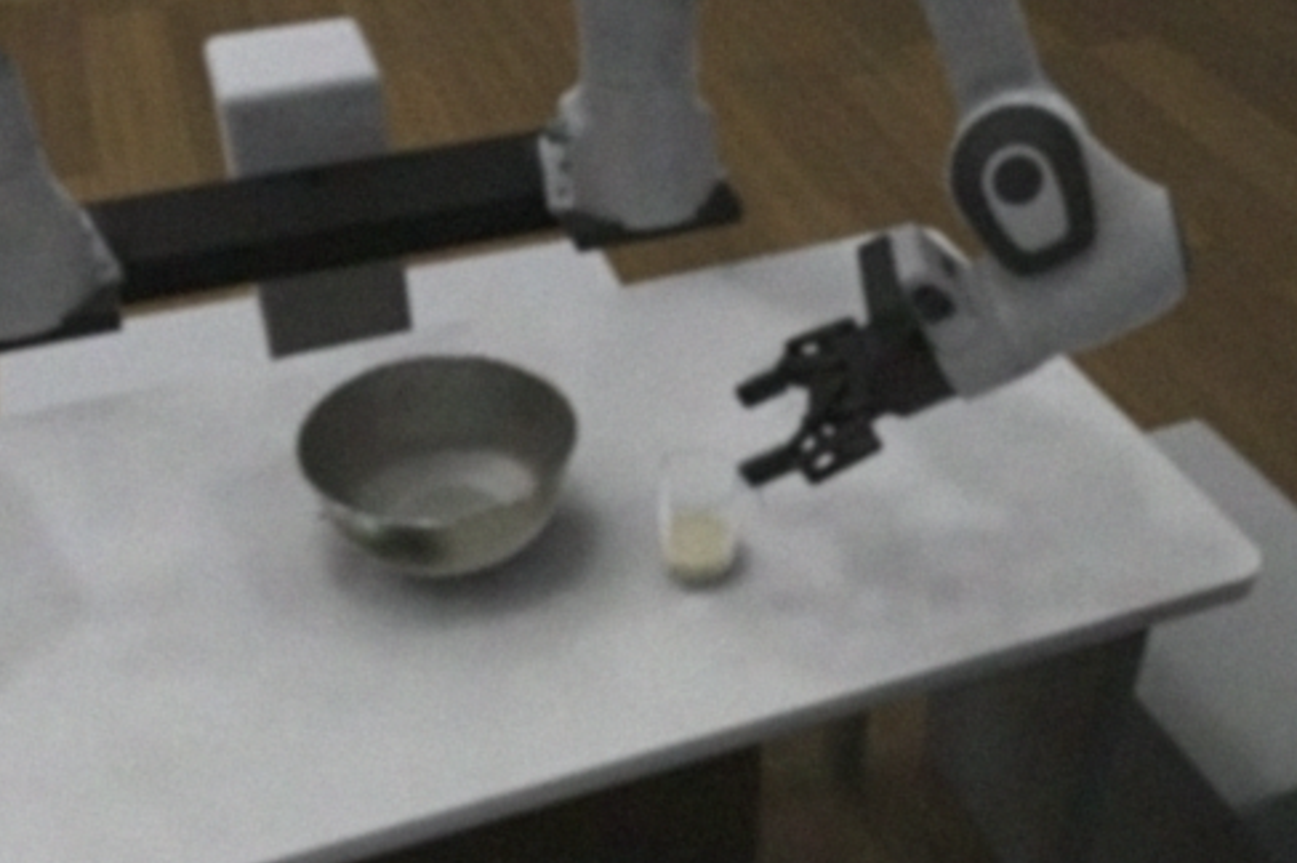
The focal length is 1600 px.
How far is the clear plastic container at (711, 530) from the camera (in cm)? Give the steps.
True size: about 9.6 cm
Opposite edges: (711, 452), (711, 577)
Size in pixels = 577 - 452 = 125 px
Depth = focal length * true size / size in pixels = 1600 * 9.6 / 125 = 122.9 cm
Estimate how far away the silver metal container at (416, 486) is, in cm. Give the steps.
True size: about 21.3 cm
Opposite edges: (295, 464), (566, 464)
Size in pixels = 566 - 295 = 271 px
Depth = focal length * true size / size in pixels = 1600 * 21.3 / 271 = 125.8 cm
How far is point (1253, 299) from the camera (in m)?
2.872
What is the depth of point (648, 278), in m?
2.960
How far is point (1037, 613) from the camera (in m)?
1.199
